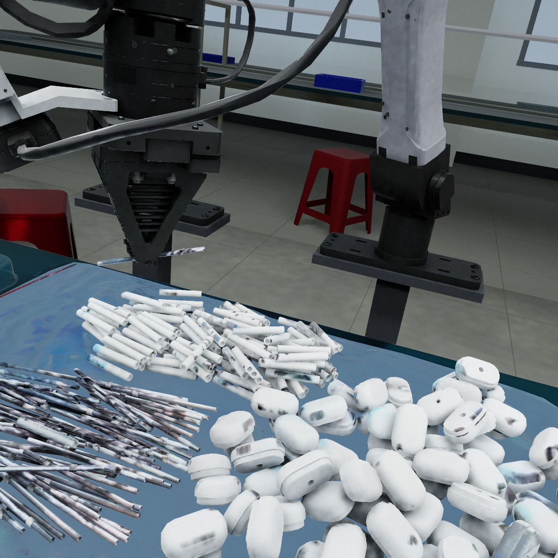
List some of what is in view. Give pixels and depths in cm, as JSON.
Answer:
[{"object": "metal rod", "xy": [34, 370], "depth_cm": 38.8}]

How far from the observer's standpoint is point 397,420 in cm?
33.3

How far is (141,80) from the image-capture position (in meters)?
0.297

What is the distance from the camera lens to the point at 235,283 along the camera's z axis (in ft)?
7.509

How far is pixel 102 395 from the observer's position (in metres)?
0.363

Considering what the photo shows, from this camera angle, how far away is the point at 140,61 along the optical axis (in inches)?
11.51

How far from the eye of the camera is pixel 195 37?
0.304m

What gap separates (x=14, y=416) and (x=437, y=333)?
1.931 metres

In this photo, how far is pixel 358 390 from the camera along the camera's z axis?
0.365 metres

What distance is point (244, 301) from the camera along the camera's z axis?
214.6 centimetres

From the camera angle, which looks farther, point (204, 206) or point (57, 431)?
point (204, 206)

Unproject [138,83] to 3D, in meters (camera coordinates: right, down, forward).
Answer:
(-0.080, -0.111, 0.298)

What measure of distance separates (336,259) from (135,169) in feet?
1.232

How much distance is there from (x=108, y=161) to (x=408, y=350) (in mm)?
315

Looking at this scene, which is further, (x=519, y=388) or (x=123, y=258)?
(x=519, y=388)

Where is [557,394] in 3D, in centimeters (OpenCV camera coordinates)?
(24.1, 9.9, 45.0)

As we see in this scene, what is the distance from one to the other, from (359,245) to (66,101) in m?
0.456

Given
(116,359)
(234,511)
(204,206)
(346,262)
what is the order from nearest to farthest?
(234,511), (116,359), (346,262), (204,206)
